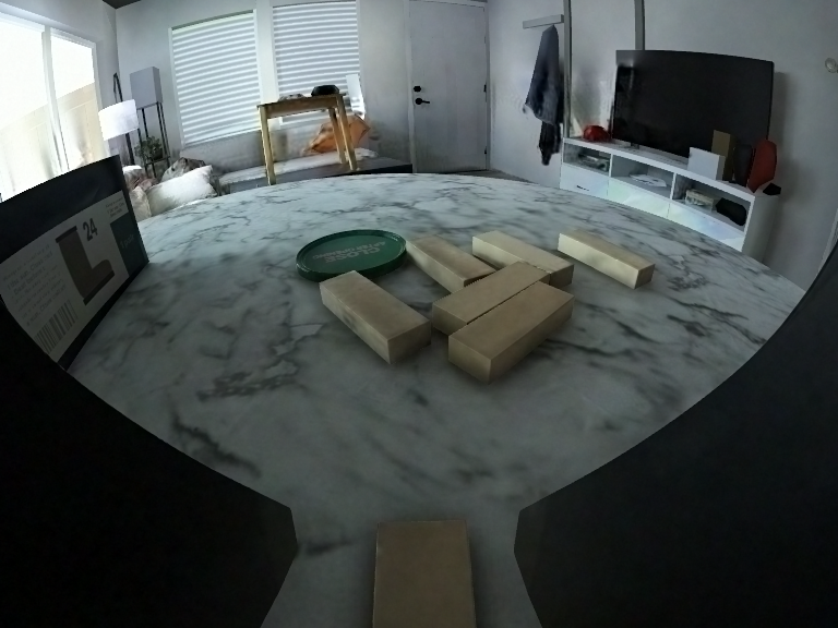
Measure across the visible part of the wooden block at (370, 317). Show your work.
Actual size ≈ 2.7 cm
Edges: (356, 333), (391, 295)
Size in pixels = √((391 − 356)² + (333 − 295)²) = 52 px
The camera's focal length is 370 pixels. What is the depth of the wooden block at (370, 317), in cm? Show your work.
Depth = focal length × actual size / size in pixels = 370 × 2.7 / 52 = 19.2 cm
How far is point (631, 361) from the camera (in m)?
0.165
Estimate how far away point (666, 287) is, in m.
0.226
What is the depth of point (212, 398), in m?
0.155
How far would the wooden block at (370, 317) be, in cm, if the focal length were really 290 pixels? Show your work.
Depth = focal length × actual size / size in pixels = 290 × 2.7 / 52 = 15.1 cm
